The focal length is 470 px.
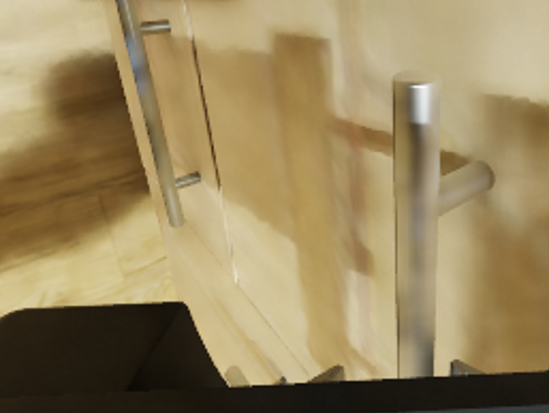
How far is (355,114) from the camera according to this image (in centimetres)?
18.0

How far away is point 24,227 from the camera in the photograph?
2.577 feet

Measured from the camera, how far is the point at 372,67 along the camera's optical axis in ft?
0.522

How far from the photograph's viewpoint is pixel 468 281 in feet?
0.502

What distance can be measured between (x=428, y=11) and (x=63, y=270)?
0.796 meters

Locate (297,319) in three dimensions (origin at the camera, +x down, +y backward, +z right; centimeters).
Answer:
(7.0, -32.9, 2.5)

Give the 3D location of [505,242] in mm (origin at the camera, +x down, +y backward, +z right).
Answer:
(11, -130, 71)

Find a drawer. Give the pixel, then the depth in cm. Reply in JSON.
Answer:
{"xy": [174, 78], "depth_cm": 40.2}

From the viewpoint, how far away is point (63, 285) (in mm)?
849

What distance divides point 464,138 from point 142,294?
0.837 meters

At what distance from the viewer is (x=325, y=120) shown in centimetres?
20.4

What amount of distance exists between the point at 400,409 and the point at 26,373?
3.3 cm

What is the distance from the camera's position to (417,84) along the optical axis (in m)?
0.097

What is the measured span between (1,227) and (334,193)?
66.2 cm

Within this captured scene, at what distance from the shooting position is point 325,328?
290mm
